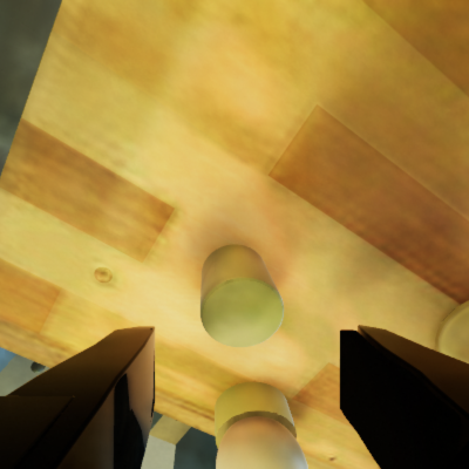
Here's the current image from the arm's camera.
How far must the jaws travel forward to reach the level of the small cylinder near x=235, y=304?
0.9 centimeters more.
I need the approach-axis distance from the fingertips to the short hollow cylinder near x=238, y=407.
4.8 centimeters more.
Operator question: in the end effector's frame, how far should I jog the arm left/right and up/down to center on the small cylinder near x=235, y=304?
Move the gripper 0.2 centimeters to the left and 1.3 centimeters up.
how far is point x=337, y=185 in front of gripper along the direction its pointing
Still 2.7 centimeters.
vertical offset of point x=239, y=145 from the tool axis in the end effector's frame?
The gripper's vertical error to point x=239, y=145, expressed in its own frame, is 6.9 centimeters up.
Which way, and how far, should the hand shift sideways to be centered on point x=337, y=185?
I'd say 4.0 centimeters to the right.
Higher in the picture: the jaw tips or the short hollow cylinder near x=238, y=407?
In the picture, the jaw tips appear higher than the short hollow cylinder near x=238, y=407.
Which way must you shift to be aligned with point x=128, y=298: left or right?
Going by the photo, left.
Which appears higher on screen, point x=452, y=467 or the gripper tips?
In the picture, the gripper tips appear higher than point x=452, y=467.
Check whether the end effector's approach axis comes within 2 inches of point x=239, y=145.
no
